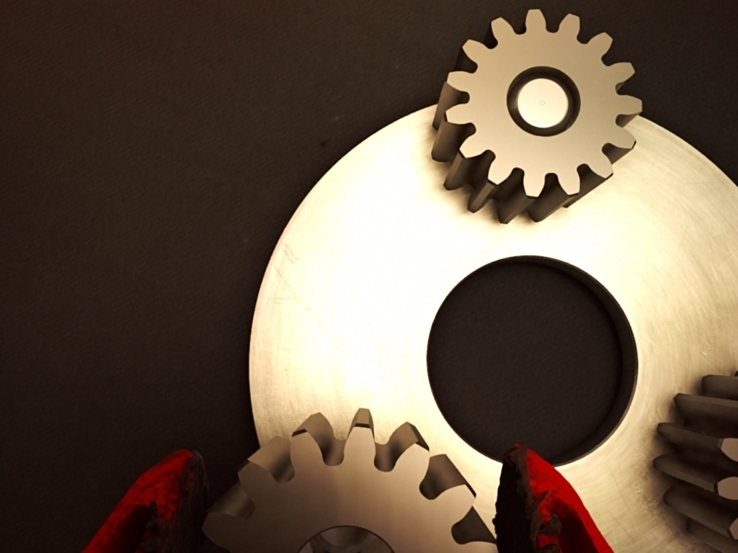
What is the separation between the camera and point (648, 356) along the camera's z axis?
0.14 metres

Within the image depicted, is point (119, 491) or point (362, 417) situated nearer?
point (362, 417)

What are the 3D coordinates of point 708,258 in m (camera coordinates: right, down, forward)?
(0.084, -0.004, 0.145)

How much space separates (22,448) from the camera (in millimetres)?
146

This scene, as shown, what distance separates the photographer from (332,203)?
0.480ft

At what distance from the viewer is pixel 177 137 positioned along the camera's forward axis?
0.514 ft

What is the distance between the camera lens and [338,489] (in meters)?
0.08

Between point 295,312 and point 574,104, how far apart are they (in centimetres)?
7.9

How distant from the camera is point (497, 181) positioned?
121 millimetres

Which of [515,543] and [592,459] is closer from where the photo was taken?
[515,543]

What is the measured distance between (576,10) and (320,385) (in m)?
0.12

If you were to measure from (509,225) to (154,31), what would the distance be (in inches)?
4.31

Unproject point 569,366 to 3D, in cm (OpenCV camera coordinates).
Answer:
(5.1, 2.3, 15.0)

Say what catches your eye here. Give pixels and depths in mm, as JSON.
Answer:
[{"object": "silver planetary gear", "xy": [253, 518], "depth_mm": 78}]

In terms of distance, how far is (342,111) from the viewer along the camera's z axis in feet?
0.52

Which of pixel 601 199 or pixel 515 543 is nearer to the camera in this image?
pixel 515 543

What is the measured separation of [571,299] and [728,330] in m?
0.04

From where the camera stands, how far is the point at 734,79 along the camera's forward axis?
159 millimetres
